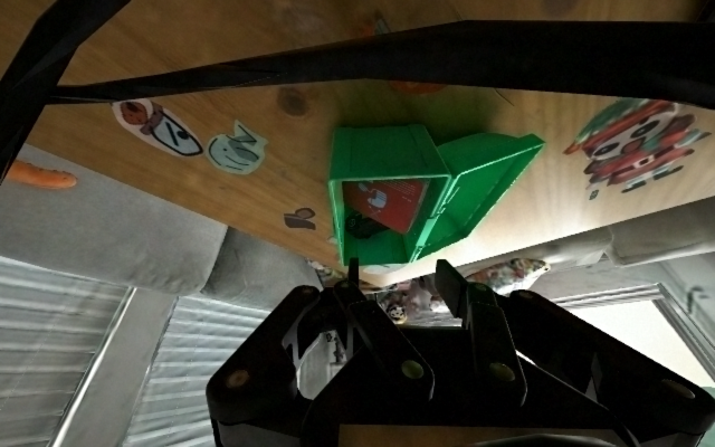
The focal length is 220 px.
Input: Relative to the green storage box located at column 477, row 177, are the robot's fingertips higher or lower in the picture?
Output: The robot's fingertips are lower in the picture.
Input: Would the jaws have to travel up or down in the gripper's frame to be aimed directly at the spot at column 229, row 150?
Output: In the tool frame, the vertical direction toward the spot at column 229, row 150 is up.
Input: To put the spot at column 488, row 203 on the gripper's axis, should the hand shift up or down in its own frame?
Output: In the gripper's frame, pointing straight at the spot at column 488, row 203 requires the gripper to move up.
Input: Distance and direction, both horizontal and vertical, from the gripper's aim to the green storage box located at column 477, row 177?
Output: The in-plane displacement between the gripper axis and the green storage box located at column 477, row 177 amounts to 3.4 inches to the right and 2.4 inches up.
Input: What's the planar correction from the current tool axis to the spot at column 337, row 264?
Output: In the gripper frame, pointing the fingers straight at the spot at column 337, row 264 calls for a shift of 2.5 inches to the left and 3.9 inches down.
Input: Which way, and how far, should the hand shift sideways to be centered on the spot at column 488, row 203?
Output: The left/right gap between the gripper fingers and the spot at column 488, row 203 measures 4.0 inches to the right.
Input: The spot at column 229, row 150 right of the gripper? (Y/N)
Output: N
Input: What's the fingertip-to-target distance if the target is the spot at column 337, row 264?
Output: Right now, the spot at column 337, row 264 is 9.6 inches from the gripper tips.
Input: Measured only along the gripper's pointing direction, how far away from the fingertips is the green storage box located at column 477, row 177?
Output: To be level with the green storage box located at column 477, row 177, the gripper must still advance 2.7 inches.
